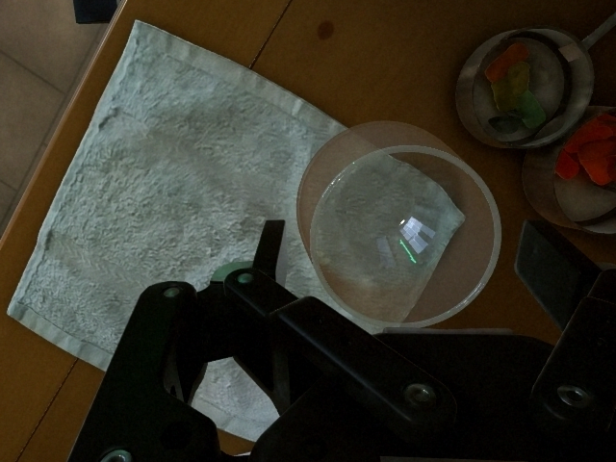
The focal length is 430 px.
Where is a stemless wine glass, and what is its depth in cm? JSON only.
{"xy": [395, 239], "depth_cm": 25.6}
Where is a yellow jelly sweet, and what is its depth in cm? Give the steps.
Pixel: (521, 68)
Edge pixels: (519, 61), (519, 96)
Size in the image = 96 - 61 = 35 px
True size ≈ 1.8 cm
Depth = focal length · true size / size in the image = 430 · 1.8 / 35 = 22.1 cm
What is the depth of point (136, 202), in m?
0.269
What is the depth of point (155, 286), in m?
0.111
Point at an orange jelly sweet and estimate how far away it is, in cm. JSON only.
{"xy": [495, 66], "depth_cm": 23.6}
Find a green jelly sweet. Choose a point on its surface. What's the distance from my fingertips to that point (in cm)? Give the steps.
Where the fingertips would meet: pixel (395, 228), depth ≈ 17.0 cm
Green jelly sweet: pixel (534, 115), depth ≈ 24.1 cm
Forward = object depth - fingertip depth = 24.1 - 17.0 = 7.1 cm
Right of the fingertips ≈ 9.3 cm
Down from the fingertips ≈ -6.5 cm
Straight-line distance = √(forward² + right² + down²) = √(7.1² + 9.3² + (-6.5)²) = 13.4 cm
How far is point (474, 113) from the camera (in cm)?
22.5
